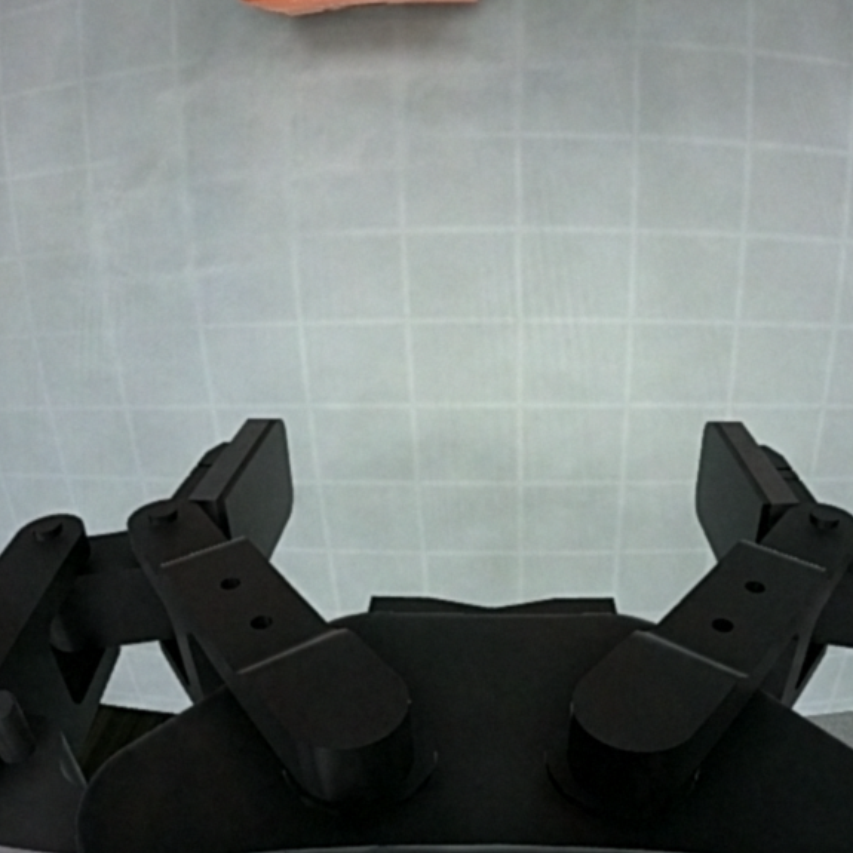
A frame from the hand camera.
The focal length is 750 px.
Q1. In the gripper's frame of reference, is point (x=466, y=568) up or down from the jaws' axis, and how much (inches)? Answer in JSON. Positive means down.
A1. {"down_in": 5.6}

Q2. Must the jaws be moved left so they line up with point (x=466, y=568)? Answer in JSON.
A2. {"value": true}

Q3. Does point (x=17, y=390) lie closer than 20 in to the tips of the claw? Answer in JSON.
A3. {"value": true}

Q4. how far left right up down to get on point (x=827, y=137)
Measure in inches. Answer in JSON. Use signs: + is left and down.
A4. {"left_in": -5.4, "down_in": -2.7}

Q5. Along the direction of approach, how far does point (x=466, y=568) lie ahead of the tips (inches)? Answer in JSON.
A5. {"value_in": 6.4}

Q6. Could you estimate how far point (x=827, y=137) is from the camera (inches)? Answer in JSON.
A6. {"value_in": 10.9}

